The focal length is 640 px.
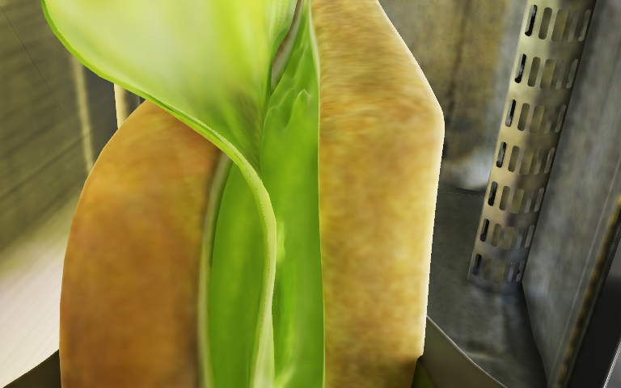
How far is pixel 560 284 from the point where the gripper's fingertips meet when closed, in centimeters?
21.3

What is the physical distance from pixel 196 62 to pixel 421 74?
28 mm

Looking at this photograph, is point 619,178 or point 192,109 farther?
point 619,178

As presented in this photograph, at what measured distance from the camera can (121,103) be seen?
0.098 m

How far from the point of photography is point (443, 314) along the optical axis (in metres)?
0.330

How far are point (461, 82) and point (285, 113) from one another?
1.213 feet

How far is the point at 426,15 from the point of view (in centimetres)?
42.7

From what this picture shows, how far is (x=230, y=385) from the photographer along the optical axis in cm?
8.3

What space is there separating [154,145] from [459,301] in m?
0.288

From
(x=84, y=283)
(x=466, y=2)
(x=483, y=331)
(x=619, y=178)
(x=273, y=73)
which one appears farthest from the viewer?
(x=466, y=2)

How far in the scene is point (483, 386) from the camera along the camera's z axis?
77 millimetres

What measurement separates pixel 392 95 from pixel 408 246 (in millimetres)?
18

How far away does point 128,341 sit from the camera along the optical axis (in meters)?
0.068

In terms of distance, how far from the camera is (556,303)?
294mm

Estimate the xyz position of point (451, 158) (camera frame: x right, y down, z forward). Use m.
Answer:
(0.104, -0.026, 0.469)

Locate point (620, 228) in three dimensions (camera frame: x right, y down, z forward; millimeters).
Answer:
(109, 12, 224)

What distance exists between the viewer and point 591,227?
10.25 inches

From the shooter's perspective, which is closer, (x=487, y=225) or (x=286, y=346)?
(x=286, y=346)

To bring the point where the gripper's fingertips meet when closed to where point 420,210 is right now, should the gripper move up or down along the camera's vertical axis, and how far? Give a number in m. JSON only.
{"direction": "up", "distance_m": 0.018}

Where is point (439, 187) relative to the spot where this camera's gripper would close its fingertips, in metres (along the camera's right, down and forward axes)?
(0.101, -0.025, 0.345)

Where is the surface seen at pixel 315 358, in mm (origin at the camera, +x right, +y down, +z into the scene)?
(1, 24, 94)

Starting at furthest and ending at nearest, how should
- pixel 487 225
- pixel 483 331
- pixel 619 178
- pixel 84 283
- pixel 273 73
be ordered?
pixel 487 225 > pixel 483 331 > pixel 619 178 > pixel 273 73 > pixel 84 283

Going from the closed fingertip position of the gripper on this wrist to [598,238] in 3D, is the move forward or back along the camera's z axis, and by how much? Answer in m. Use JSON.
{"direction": "forward", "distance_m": 0.130}

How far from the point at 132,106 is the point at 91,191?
2.9cm

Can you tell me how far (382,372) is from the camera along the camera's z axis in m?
0.085

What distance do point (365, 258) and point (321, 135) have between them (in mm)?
16

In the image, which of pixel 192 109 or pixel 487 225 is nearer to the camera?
pixel 192 109
